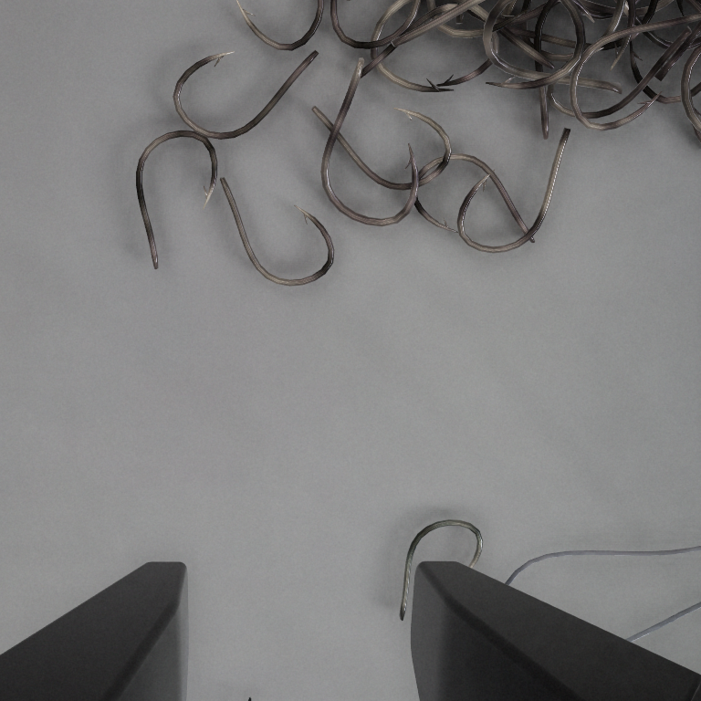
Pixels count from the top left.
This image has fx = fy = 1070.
Measured only along the gripper's pointing direction, how far away from the fingertips is the fishing hook @ (557, 76)? Answer in a sentence.
Answer: I'd say 2.5 centimetres.
How far off is the surface at (36, 620) from whoever took this picture? Tell me briefly.
Answer: About 14.5 centimetres from the camera.
In which direction and by how much should the end effector translate sideways to align with the fishing hook @ (557, 76)? Answer in a sentence.
Answer: It's 2.7 centimetres to the right.
Where's the surface at (36, 620) relative to the claw, left or right? Tell me briefly.
Answer: The surface at (36, 620)? left.
